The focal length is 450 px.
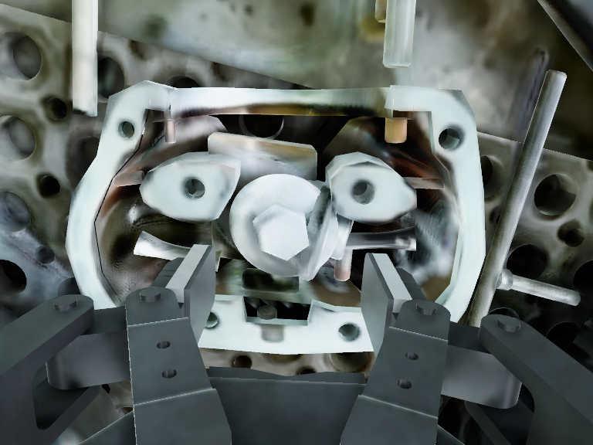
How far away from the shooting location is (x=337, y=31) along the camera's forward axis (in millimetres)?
200

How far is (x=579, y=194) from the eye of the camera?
0.209 m

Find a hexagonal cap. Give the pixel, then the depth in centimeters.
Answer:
[277, 199], 16.1 centimeters

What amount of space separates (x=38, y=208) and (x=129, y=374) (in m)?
0.133

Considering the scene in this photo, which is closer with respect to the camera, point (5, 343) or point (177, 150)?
point (5, 343)

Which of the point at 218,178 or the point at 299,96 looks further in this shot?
the point at 299,96

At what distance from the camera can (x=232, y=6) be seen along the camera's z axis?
0.197 m

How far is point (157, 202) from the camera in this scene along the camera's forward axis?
162 mm

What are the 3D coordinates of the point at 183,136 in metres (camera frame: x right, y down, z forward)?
(-0.046, -0.035, 0.181)

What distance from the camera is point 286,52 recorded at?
7.99 inches

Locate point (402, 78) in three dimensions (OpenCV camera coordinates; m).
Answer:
(0.049, -0.067, 0.207)

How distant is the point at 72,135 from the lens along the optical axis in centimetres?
19.8

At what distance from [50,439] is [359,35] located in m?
0.186

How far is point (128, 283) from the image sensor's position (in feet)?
0.615

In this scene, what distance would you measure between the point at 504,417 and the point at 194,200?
116 mm

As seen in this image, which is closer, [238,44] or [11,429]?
[11,429]

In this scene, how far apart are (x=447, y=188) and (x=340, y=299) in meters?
0.061

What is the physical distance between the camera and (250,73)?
0.192 m

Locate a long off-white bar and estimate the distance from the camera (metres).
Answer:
[80, 86], 0.188 metres
